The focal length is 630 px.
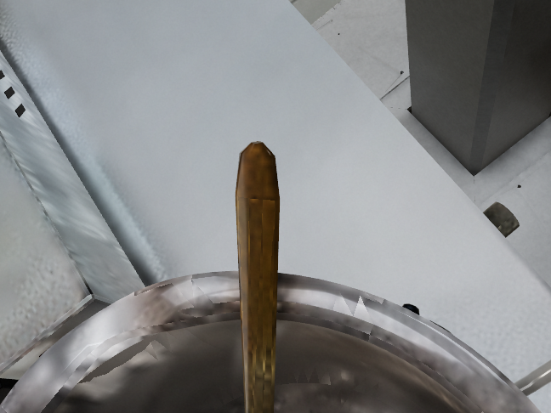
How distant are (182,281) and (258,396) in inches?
1.06

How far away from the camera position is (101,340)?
12.5 cm

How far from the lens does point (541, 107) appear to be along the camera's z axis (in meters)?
0.722

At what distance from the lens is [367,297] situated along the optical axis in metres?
0.116

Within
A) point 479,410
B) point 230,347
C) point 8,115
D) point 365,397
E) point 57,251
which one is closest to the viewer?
point 479,410

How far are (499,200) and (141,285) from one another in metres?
0.611

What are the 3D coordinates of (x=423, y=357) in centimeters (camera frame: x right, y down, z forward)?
(2.6, 2.6, 11.1)

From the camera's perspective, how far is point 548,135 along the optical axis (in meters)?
0.772

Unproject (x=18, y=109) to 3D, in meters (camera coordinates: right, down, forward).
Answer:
(-0.101, -0.038, 0.246)

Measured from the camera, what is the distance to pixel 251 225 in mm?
110

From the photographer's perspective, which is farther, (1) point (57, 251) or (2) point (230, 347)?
(1) point (57, 251)

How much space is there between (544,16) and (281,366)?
1.489 feet

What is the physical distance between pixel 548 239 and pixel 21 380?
70.6 centimetres

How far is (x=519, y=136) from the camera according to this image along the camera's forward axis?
76.1 centimetres

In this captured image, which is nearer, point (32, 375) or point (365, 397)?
point (32, 375)

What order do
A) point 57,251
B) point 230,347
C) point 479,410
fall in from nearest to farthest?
1. point 479,410
2. point 230,347
3. point 57,251

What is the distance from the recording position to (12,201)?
197 millimetres

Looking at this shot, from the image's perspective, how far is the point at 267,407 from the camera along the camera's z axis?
12.4 cm

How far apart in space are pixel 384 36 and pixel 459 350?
79.8cm

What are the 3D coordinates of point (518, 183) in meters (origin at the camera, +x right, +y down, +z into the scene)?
(0.285, -0.026, 0.759)

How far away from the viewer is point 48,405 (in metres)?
0.123

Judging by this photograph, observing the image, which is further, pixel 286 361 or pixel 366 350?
pixel 286 361

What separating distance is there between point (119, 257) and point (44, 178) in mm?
40
